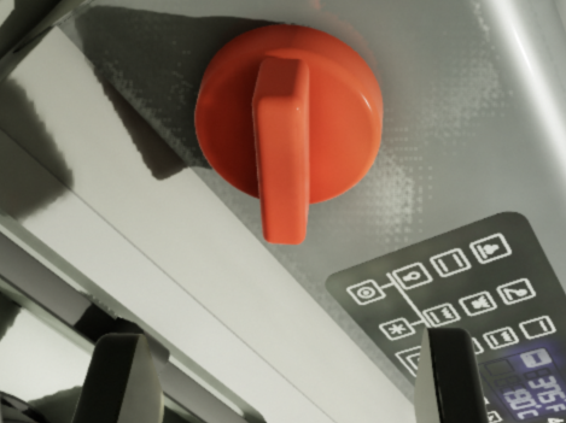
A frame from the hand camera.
The surface at column 122, row 15 is located 0.08 m from the end effector's fingertips.
Distance from the fingertips to the surface at column 47, row 10: 0.10 m.
